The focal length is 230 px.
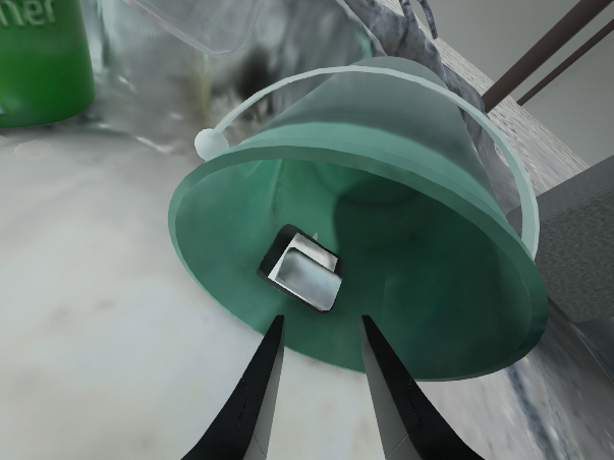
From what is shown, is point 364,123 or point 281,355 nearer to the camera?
point 364,123

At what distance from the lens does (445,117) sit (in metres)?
0.115

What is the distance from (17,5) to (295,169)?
238 millimetres

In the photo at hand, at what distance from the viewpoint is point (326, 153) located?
63 millimetres

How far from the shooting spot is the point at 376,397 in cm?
9.9

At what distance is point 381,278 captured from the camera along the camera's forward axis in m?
0.223

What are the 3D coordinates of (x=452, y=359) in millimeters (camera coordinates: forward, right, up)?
(133, 84, -75)

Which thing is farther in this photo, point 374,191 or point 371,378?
point 374,191

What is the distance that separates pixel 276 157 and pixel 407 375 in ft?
0.307

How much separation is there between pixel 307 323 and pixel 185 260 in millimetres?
114

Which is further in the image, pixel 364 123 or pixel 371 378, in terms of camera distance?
pixel 371 378

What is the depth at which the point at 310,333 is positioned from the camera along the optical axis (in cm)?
19.7

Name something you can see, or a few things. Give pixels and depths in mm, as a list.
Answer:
- small silvery slab [322, 285]: 178 mm

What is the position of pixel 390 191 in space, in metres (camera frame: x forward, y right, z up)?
(0.287, 0.102, 0.048)

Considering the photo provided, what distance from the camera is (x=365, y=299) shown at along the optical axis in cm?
21.3

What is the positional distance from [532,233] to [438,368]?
0.092 metres

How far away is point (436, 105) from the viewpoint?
0.402ft

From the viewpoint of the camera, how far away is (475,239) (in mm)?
149
